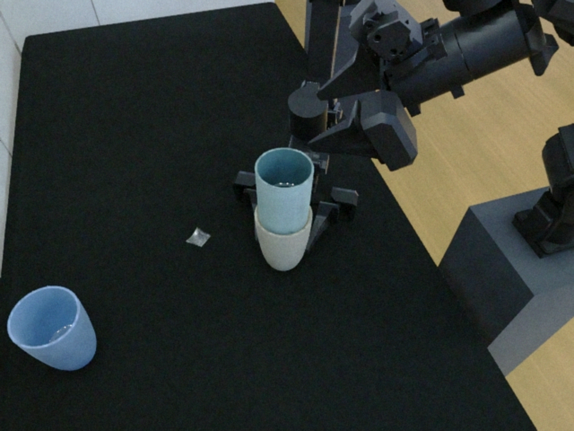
(1) Checking: how far is the pale teal cup located at column 291, row 168 from my camera right now, in centimeters? Round it.
Solution: 59
(2) Assess if the surface at column 242, row 303 is at a larger distance from the camera than the surface at column 438, row 79.
Solution: yes
(3) the depth at the cream cup located at column 280, row 255, in centimeters? Round it.
Solution: 62
(4) What depth does the camera see the blue cup located at column 38, row 321 at, in centimeters? Round it.
Solution: 56
